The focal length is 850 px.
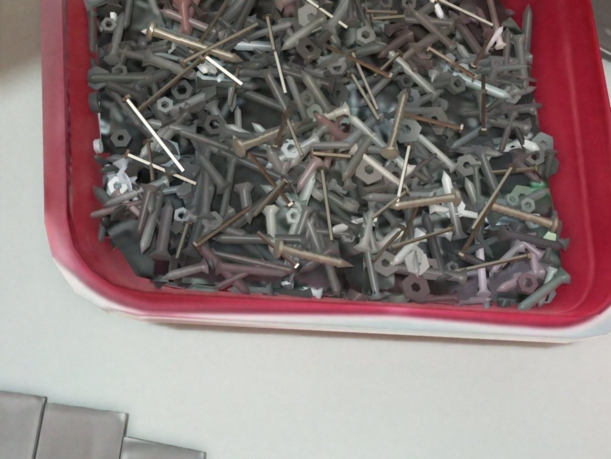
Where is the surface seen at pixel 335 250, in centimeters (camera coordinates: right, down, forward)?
(1.1, 0.7, 29.9)

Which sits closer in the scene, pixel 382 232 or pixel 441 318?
pixel 441 318

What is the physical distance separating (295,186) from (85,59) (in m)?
0.09

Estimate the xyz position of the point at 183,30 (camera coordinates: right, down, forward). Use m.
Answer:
(-0.045, -0.073, 0.314)

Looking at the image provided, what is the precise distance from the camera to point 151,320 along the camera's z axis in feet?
0.88

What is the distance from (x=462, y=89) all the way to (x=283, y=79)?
0.228 feet

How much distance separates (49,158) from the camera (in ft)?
0.89

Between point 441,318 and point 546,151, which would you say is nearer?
point 441,318

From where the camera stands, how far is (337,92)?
0.32m

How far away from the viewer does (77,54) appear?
0.964 feet

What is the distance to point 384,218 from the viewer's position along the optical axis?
0.31 m

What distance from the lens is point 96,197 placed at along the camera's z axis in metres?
0.29

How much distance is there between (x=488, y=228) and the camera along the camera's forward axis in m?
0.32

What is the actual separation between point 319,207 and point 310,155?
1.9 cm

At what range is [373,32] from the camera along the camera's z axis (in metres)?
0.33

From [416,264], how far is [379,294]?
17 millimetres

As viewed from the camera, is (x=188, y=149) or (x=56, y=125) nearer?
(x=56, y=125)

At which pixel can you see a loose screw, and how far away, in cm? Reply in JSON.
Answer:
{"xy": [238, 145], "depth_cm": 29.8}
